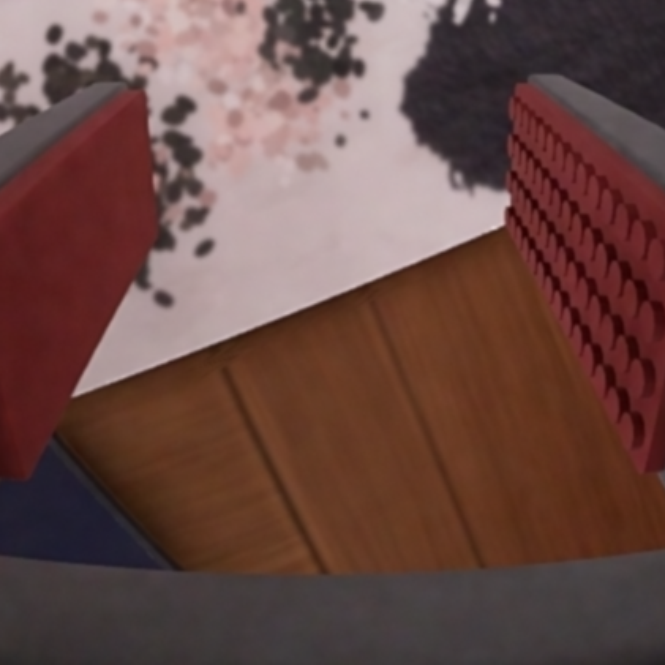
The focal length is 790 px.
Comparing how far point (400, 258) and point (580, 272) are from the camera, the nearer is point (580, 272).
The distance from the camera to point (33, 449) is 63 millimeters.
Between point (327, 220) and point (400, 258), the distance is 21 millimeters.
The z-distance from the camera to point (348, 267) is 192 millimeters.
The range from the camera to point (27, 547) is 191 millimeters.
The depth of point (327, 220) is 189 millimeters.
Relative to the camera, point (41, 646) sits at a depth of 22 millimeters.
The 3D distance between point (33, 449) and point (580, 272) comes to 53 millimeters.
